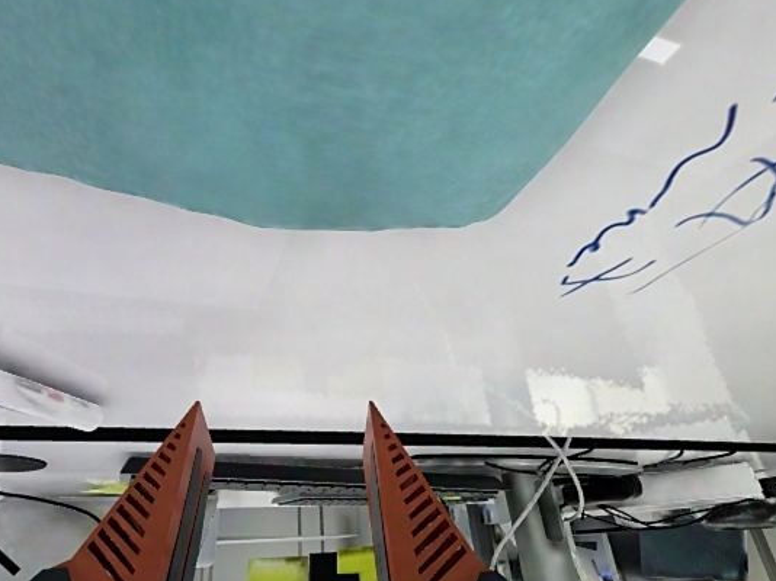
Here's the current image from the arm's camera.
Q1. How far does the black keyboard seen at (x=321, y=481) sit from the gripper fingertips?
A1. approximately 397 millimetres

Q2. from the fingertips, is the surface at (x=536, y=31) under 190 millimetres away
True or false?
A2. true

